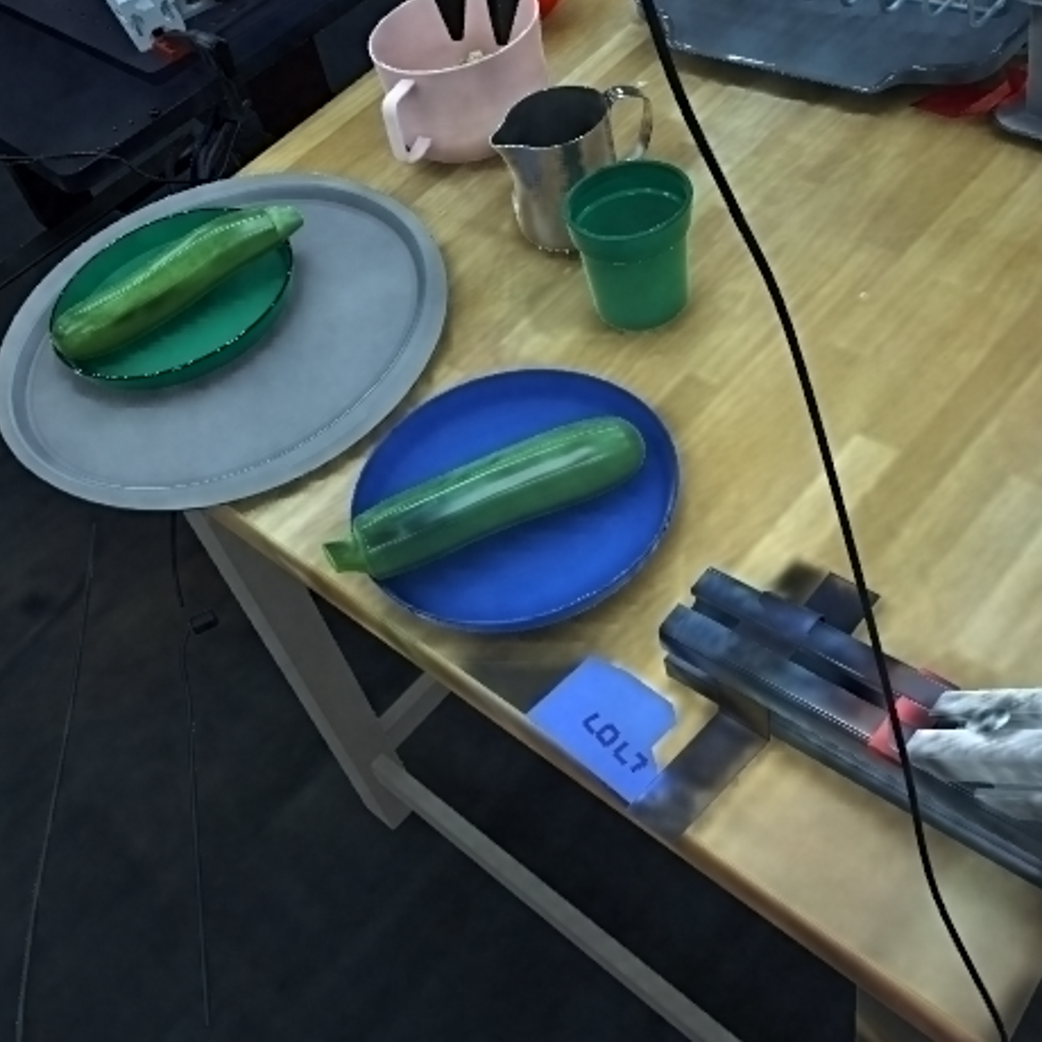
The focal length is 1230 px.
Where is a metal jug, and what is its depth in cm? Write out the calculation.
Pixel: (540, 143)
Edges: (518, 212), (608, 88)
Span in the image = √((608 − 518)² + (212 − 88)²) = 153 px
Physical span ≈ 9.7 cm
Depth = focal length × physical span / span in the image = 1230 × 9.7 / 153 = 78.0 cm
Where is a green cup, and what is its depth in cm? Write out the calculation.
Pixel: (648, 272)
Edges: (627, 161), (627, 330)
Span in the image = 330 − 161 = 169 px
Physical span ≈ 10.1 cm
Depth = focal length × physical span / span in the image = 1230 × 10.1 / 169 = 73.5 cm
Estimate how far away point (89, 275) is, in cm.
93.1
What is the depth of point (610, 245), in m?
0.704
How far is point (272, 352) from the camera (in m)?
0.839
